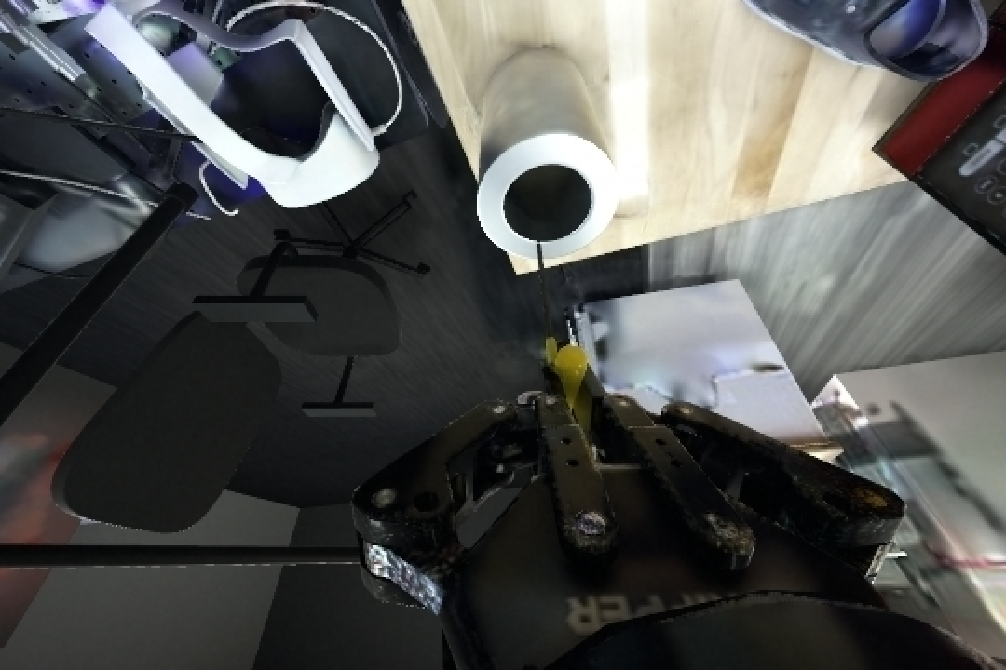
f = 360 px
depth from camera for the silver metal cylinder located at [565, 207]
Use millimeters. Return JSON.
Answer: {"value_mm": 295}
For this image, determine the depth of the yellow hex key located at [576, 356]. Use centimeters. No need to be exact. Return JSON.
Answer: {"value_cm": 15}
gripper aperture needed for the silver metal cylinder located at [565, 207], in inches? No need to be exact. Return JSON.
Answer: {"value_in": 3}
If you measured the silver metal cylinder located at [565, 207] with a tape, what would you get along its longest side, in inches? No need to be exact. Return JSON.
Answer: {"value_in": 7}
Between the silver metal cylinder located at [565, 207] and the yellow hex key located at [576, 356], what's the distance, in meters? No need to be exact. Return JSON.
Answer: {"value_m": 0.19}
